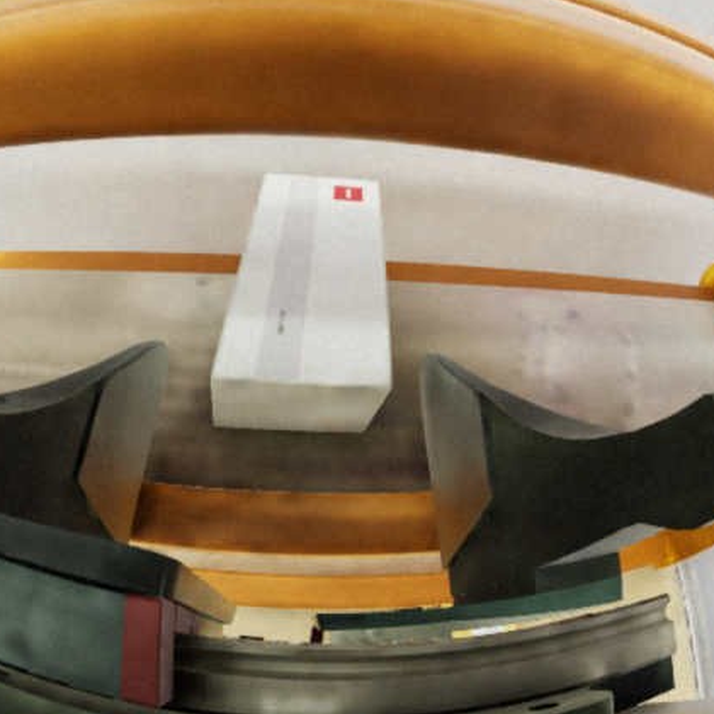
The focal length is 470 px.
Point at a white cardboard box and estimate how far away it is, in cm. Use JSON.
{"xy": [277, 351], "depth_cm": 13.8}
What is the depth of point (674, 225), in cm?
27.3
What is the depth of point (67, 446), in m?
0.09
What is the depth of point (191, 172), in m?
0.26
